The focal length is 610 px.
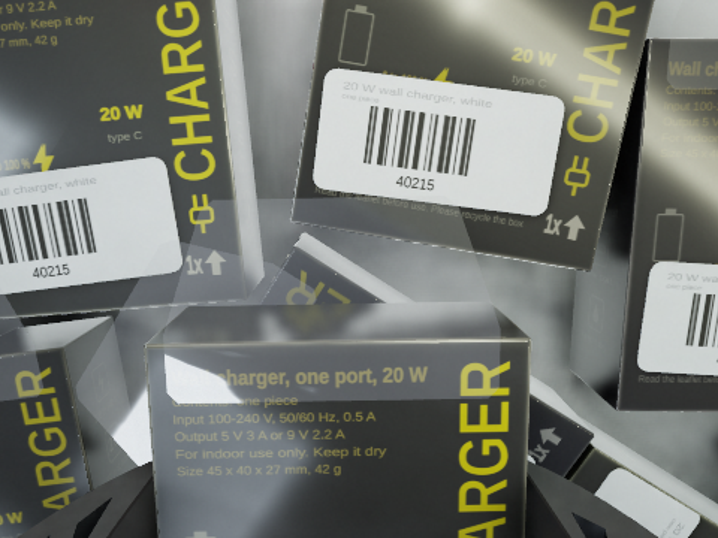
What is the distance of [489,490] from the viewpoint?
0.12 m

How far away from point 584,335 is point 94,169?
0.14 meters

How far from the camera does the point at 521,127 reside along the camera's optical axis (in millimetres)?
142

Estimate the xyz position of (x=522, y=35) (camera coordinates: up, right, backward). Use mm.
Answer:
(53, 37, -139)

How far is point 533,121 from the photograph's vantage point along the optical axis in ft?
0.47

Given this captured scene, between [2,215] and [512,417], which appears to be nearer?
[512,417]

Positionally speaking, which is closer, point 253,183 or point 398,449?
point 398,449

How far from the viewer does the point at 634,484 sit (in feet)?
0.52

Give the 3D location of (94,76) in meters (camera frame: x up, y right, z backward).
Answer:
(0.044, -0.061, -0.138)

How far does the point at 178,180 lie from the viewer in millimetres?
142

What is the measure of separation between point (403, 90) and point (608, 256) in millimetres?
69

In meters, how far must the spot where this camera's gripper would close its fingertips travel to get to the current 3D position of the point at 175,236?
0.07

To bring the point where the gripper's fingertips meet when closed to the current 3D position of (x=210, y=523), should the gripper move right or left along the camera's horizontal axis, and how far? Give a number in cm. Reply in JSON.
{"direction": "left", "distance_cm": 2.6}

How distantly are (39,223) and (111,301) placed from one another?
25mm

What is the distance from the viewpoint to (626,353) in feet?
0.50

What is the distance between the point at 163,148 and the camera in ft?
0.46

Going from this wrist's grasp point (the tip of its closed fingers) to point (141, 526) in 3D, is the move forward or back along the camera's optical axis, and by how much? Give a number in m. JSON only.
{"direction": "back", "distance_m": 0.019}

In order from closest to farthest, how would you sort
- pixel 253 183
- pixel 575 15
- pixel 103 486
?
pixel 103 486
pixel 575 15
pixel 253 183

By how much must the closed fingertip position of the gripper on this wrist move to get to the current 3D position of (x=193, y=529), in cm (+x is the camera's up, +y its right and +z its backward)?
(-0.2, -2.9, 1.3)

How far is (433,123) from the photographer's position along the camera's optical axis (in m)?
0.14

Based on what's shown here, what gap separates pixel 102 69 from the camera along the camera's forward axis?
0.14 meters

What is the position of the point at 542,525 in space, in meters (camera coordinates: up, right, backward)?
(-0.048, 0.034, -0.115)

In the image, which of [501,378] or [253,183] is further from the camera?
[253,183]

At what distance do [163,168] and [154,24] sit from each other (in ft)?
0.10

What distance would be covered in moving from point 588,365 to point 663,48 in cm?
8.3

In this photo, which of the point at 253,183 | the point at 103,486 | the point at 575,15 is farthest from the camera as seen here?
the point at 253,183

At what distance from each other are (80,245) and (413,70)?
0.09 metres
